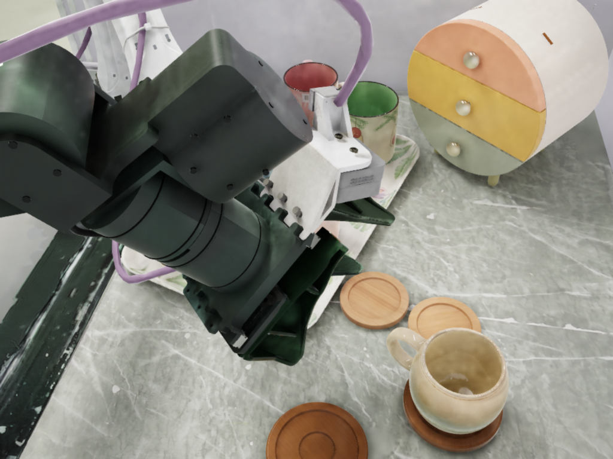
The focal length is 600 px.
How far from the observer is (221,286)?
0.38 metres

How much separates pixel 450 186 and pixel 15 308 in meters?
0.66

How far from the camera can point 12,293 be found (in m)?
0.83

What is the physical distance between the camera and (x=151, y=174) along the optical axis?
0.30 meters

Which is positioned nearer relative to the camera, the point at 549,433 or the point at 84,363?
the point at 549,433

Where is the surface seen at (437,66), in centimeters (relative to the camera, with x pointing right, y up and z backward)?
(19.4, 24.1, -89.3)

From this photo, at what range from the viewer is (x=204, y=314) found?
0.40 meters

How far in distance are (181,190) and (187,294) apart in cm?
11.6

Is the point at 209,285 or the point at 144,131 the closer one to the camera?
the point at 144,131

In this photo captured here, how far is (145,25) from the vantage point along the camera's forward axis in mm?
609

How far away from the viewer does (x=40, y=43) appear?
0.23 metres

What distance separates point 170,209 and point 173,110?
0.198ft

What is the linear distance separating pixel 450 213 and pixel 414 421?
35.8 centimetres

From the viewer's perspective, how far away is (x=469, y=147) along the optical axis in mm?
924

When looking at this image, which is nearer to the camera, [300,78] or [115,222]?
[115,222]

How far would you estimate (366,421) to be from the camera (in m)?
0.69

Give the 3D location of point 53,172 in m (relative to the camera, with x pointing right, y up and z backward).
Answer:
(-0.114, 0.026, -0.272)
